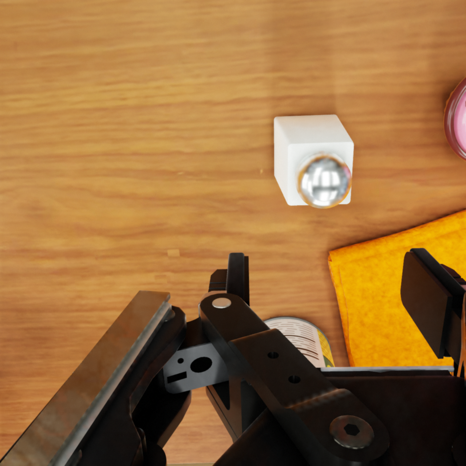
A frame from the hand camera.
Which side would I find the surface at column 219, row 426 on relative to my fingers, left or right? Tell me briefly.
Left for the surface at column 219, row 426.
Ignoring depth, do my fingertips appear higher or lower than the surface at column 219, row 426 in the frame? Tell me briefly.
The fingertips are higher in the frame.
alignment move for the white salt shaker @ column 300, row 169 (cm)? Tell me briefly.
Go 0.8 cm to the left and 3.4 cm up.
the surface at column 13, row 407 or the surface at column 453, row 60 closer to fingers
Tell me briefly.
Nearer: the surface at column 453, row 60
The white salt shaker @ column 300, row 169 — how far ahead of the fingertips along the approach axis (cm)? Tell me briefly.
Close to 2.7 cm.
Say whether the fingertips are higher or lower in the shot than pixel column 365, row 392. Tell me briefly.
In the shot, the fingertips appear higher than pixel column 365, row 392.
